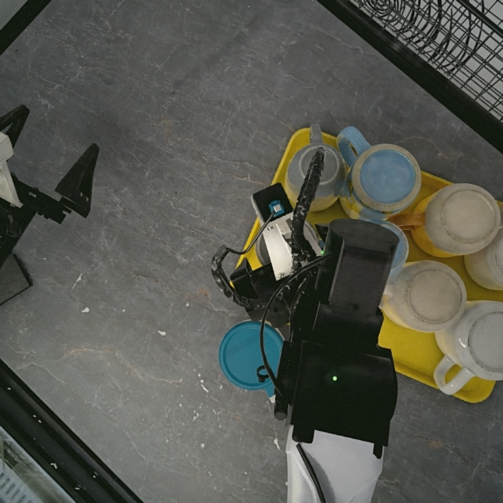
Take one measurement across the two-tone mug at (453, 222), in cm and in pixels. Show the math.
True size: about 11.5 cm
Opposite edges: (416, 243), (495, 200)
Apparent size = sqrt((495 - 416)^2 + (243 - 200)^2) = 90 px
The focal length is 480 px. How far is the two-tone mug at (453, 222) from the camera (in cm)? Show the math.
Depth = focal length * true size / apparent size = 480 * 11.5 / 90 = 61.3 cm
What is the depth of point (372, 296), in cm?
35.8
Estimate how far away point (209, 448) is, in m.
0.666
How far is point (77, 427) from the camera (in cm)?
67.9
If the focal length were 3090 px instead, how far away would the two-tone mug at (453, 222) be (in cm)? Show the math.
Depth = focal length * true size / apparent size = 3090 * 11.5 / 90 = 394.8 cm
